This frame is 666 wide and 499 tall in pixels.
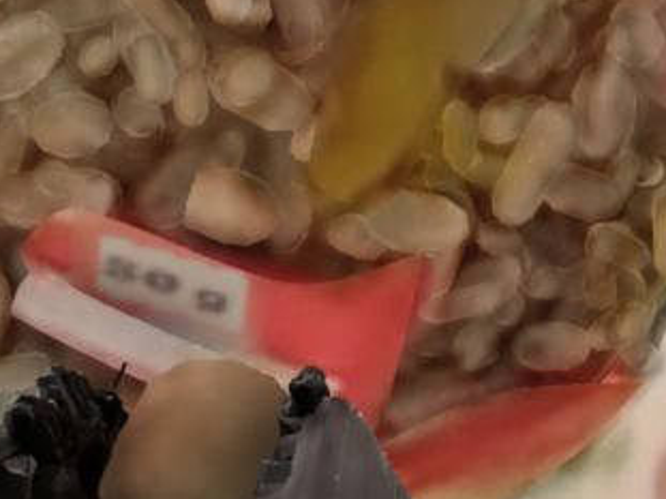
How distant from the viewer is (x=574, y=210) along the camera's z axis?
280mm

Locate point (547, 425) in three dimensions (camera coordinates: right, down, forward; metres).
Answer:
(0.045, 0.037, 0.268)

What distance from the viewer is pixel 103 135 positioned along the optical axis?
0.254 meters

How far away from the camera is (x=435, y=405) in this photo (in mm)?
306

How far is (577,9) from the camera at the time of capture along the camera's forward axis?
272mm

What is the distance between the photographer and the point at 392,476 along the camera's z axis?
0.229 feet

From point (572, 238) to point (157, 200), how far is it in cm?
9.3

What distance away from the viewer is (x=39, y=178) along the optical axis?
270 mm

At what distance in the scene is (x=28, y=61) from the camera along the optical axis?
0.814 feet

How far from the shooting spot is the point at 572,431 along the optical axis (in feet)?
0.874

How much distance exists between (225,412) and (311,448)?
0.048 feet

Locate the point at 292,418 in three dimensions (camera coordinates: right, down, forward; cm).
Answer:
(-0.3, 1.1, 8.7)

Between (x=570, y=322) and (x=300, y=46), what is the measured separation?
0.300ft
